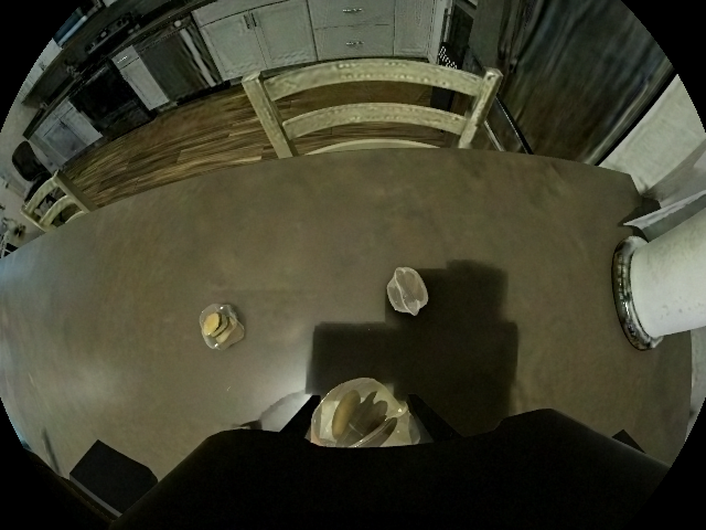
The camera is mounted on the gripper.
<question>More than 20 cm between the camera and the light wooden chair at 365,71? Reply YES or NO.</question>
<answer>YES</answer>
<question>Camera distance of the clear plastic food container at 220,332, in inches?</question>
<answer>~8.8 in</answer>
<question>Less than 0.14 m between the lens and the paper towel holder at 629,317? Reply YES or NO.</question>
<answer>NO</answer>
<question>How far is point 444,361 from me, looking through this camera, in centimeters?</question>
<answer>~22.9 cm</answer>
